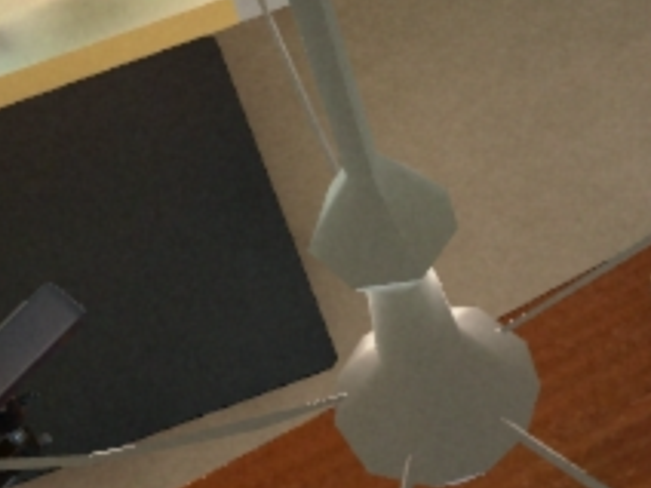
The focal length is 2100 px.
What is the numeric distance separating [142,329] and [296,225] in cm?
27.6

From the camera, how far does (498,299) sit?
3017 mm

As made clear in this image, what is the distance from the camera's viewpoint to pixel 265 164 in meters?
3.236

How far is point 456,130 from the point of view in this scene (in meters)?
3.203

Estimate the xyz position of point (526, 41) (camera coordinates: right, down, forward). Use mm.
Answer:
(314, -317, 3274)

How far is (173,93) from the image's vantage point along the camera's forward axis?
3.342 metres

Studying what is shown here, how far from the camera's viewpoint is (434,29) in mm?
3323

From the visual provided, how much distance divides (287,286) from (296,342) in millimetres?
98

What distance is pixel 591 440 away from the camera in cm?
199.6

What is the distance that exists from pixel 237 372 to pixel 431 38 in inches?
25.69

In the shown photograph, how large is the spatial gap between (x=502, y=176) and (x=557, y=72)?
8.25 inches

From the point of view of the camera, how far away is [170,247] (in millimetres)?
3175

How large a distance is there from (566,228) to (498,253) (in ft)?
0.347

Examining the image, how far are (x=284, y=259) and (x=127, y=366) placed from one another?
0.909 feet

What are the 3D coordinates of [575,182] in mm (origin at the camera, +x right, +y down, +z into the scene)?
(371, -91, 3105)

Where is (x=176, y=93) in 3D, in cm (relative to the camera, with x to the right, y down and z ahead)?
(-23.3, -23.6, 334.1)

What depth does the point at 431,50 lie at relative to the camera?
3300 mm

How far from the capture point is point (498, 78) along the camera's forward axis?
3.243m
